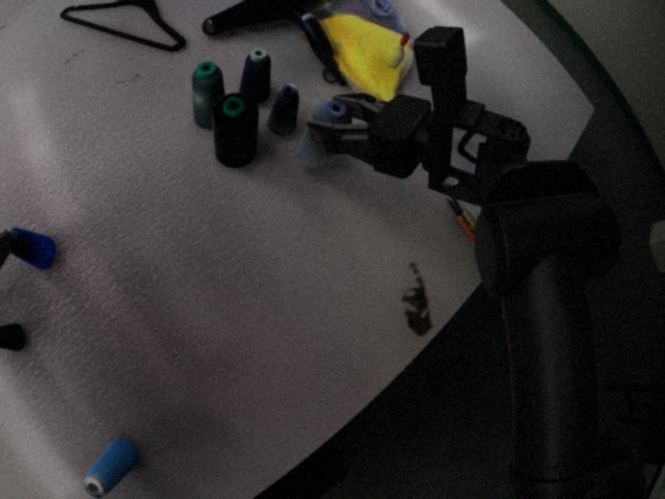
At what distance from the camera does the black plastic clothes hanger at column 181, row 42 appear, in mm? ~456 mm
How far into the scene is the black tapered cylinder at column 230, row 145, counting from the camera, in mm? ~381 mm
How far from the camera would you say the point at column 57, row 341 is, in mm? ~320 mm
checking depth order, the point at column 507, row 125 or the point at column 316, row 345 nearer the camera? The point at column 507, row 125
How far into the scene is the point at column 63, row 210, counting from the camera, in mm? ~358 mm
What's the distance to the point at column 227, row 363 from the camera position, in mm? ~385 mm
